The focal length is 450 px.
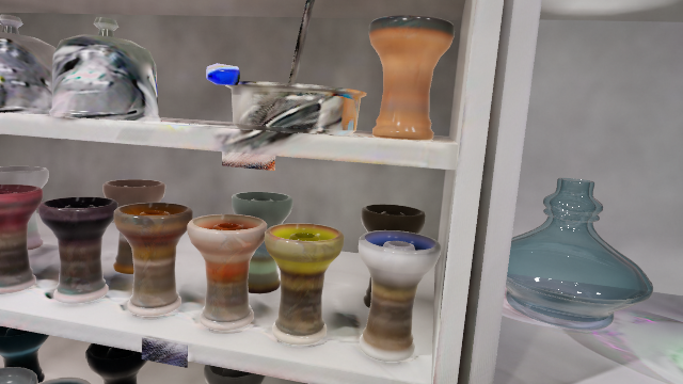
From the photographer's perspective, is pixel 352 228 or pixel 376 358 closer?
pixel 376 358

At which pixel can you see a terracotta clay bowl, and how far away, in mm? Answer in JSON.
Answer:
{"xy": [402, 49], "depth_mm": 289}

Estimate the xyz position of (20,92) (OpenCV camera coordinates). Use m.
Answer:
(-0.255, -0.079, 0.356)

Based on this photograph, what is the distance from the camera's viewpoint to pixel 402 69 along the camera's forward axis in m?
0.29

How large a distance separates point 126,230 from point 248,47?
325 millimetres

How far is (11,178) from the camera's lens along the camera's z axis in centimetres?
48.5

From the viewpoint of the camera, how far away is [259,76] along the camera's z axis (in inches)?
22.98

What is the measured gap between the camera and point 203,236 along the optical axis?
0.33m

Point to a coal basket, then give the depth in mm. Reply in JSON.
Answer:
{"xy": [304, 111], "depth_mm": 290}

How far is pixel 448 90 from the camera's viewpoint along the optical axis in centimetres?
53.6

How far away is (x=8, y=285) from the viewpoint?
39.5 centimetres

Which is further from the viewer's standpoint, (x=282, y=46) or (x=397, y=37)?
(x=282, y=46)

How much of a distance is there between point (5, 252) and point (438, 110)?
1.519ft

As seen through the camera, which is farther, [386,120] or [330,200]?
[330,200]

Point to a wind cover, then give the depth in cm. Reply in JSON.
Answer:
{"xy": [90, 66], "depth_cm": 32.9}

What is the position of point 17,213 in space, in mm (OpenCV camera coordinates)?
(-277, 19, 383)

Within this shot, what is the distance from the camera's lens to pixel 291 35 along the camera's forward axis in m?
0.57

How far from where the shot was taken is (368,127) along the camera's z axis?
0.56m

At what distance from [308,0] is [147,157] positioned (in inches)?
17.04

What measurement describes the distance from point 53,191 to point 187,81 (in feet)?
0.92
